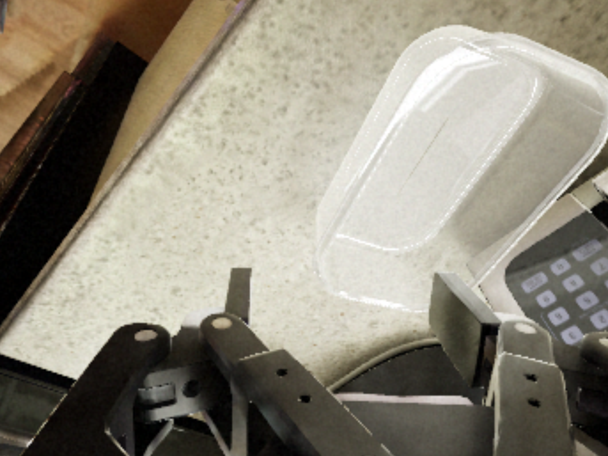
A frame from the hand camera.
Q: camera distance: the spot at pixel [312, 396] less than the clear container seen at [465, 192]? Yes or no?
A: yes
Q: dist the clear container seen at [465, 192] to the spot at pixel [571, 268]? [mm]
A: 92 millimeters
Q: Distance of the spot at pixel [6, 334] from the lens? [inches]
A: 16.1 inches
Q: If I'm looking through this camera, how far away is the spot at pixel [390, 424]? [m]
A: 0.091 meters
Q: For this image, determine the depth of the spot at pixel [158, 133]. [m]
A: 0.305 meters
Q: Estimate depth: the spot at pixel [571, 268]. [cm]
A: 31.5 centimeters
